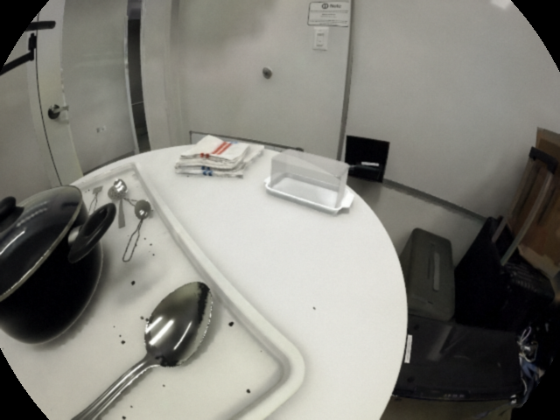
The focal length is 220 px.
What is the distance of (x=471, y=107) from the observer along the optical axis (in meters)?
0.54

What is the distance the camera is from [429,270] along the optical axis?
2.195 ft

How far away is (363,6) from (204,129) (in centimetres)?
126.2

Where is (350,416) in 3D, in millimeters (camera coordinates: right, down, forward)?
(64, 188, 123)

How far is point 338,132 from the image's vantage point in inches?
37.29

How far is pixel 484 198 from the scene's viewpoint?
657mm

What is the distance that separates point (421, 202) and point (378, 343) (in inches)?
35.60

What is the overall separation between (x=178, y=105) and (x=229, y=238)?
1.57 meters

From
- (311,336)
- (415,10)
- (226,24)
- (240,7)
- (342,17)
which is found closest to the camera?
(311,336)

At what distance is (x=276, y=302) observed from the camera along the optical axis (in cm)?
23.4

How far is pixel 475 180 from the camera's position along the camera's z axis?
0.66 metres

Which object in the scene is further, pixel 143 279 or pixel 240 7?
pixel 240 7

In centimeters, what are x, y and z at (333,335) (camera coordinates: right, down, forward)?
(5.8, 13.5, 19.9)

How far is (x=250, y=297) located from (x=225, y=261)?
0.07m

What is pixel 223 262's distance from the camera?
0.28m

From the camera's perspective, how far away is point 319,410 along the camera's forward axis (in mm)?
131

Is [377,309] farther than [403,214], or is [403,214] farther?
[403,214]
